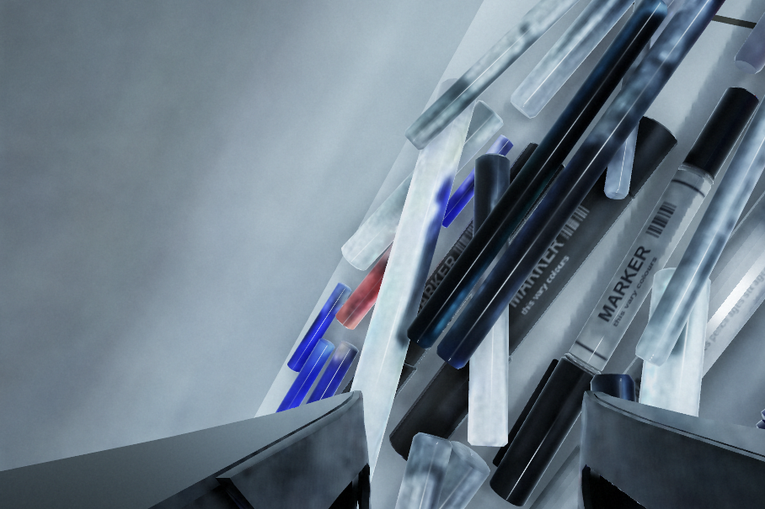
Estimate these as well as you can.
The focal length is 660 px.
Q: How far ahead of your fingertips is the pen seen at (x=626, y=38), counting only the way the gripper faces?
A: The pen seen at (x=626, y=38) is 113 millimetres ahead.
Q: Approach-axis distance from fingertips to the spot at pixel (x=483, y=198), please.
A: Around 113 millimetres forward.
Q: What's the planar correction from the current tool axis to the spot at pixel (x=483, y=198)?
A: 10 millimetres right and 17 millimetres up, roughly.
Q: Can you see if the pen seen at (x=626, y=38) is left of the fingertips? Answer yes or no.
A: no
Q: would 200 millimetres of forward travel leave the gripper short of the spot at pixel (x=373, y=294)
Answer yes or no.
A: no
Q: Before grasping the spot at pixel (x=373, y=294), should you move the gripper right? Answer yes or no.
A: no
Q: what's the forward distance to the spot at pixel (x=440, y=157) from the fingertips along the gripper's axis
A: Roughly 130 millimetres.
